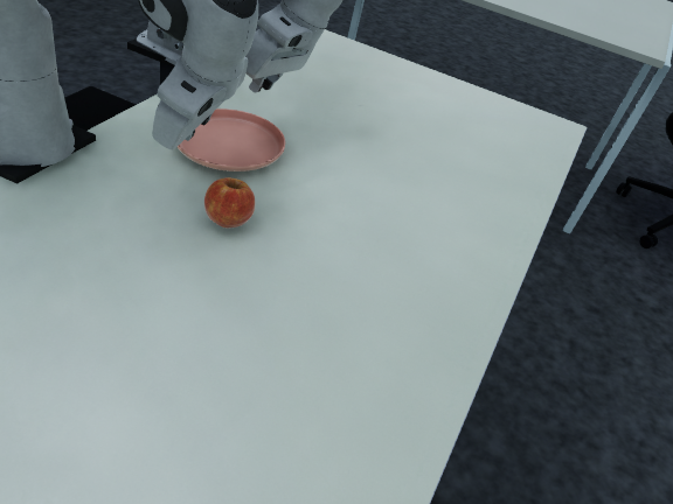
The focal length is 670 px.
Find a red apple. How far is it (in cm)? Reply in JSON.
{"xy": [226, 202], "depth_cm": 98.8}
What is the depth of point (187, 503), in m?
0.684
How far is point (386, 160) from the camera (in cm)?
129.0
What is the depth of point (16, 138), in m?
1.013
